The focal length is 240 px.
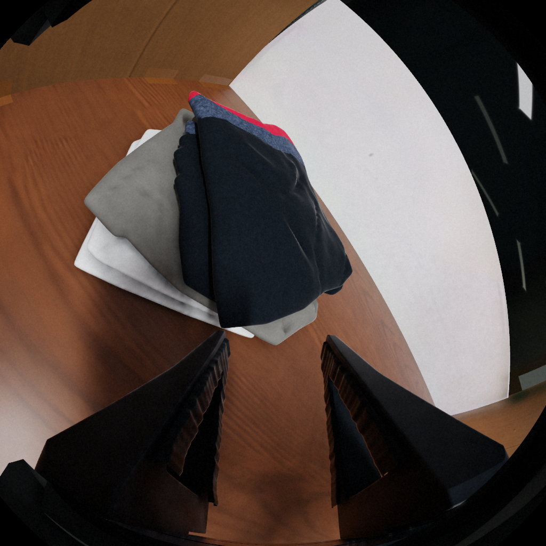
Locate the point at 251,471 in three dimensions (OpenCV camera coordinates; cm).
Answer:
(-2.1, 19.9, 18.7)

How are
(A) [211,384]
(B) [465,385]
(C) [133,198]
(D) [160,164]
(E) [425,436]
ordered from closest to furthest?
1. (E) [425,436]
2. (A) [211,384]
3. (C) [133,198]
4. (D) [160,164]
5. (B) [465,385]

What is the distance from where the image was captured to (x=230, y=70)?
425 mm

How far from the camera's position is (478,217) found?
0.438m

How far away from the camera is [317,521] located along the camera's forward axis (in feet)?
0.656

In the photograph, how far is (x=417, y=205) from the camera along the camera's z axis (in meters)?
0.497

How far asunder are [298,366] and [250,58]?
25.72 inches

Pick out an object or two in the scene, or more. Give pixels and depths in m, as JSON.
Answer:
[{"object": "dark folded clothing", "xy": [231, 199], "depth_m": 0.189}]

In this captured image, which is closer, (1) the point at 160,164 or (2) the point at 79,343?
(2) the point at 79,343

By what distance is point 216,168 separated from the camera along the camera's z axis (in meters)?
0.189

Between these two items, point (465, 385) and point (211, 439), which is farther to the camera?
point (465, 385)

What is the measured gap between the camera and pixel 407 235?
1.792 feet

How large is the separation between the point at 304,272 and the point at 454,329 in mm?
710

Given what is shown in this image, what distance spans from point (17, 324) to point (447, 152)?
2.347 ft

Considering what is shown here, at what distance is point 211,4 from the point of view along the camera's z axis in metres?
0.200

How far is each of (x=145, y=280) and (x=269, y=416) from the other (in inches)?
7.38

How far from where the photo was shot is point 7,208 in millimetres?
108

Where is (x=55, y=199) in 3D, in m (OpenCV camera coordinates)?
(-0.192, -0.065, 0.147)
